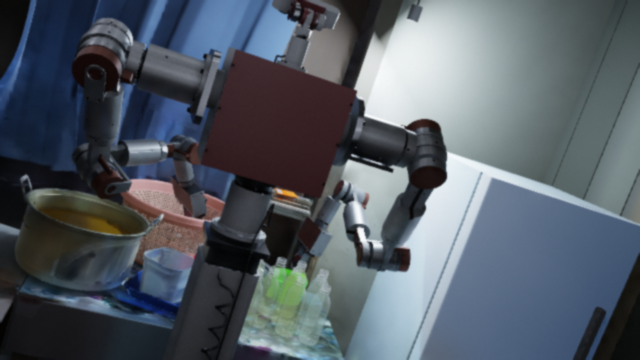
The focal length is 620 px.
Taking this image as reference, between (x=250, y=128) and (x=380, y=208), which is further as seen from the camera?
(x=380, y=208)

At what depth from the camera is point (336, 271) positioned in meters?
2.416

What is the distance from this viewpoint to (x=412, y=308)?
1.890 m

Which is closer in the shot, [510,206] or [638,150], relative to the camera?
[510,206]

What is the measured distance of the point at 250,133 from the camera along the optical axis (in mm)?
1355

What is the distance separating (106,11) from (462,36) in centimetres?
125.6

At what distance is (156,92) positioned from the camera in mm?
1347

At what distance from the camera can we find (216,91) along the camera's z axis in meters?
1.357

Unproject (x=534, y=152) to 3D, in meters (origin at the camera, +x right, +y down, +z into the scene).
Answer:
(0.856, -0.110, 2.489)

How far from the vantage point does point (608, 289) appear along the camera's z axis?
179.6 centimetres

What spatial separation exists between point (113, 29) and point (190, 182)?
718mm

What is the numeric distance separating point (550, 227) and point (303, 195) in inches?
39.11

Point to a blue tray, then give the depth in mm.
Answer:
(153, 300), 1719 mm

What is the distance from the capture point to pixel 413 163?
1.503m

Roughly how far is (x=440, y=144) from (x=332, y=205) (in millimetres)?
603

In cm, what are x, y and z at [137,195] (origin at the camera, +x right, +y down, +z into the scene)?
(-62.8, 5.3, 214.8)

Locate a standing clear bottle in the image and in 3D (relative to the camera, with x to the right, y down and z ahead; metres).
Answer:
(312, 320), at (-0.022, 0.406, 1.802)

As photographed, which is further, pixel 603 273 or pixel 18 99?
pixel 18 99

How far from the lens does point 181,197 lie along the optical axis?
2003mm
